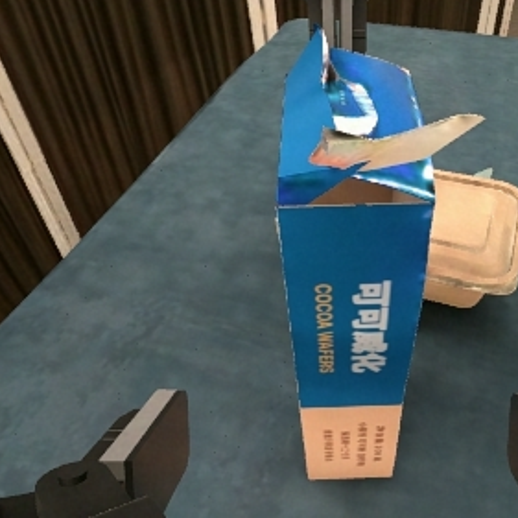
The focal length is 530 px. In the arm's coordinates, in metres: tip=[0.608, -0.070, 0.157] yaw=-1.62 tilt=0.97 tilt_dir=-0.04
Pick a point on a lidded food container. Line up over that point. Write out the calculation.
Lidded food container: pixel (452, 297)
Spot straight below the gripper: below the image
Offset right in the image ≈ 0.080 m
Offset up in the image ≈ 0.187 m
Image right, in the arm's axes = (cos(yaw), sin(yaw)) = (cos(-1.62), sin(-1.62)) = (-0.049, -0.999)
Image up, in the arm's axes = (-sin(yaw), cos(yaw)) = (0.999, -0.049)
Move = offset right * image right + offset up * image up = 0.080 * (-0.049, -0.999) + 0.187 * (0.999, -0.049) = (0.183, -0.089) m
Goal = tip + move = (0.608, -0.070) + (0.183, -0.089) = (0.791, -0.159) m
Distance to move = sqrt(0.183^2 + (-0.089)^2) = 0.203 m
Lined up before the move (within 0.02 m)? 0.203 >= 0.02, so no
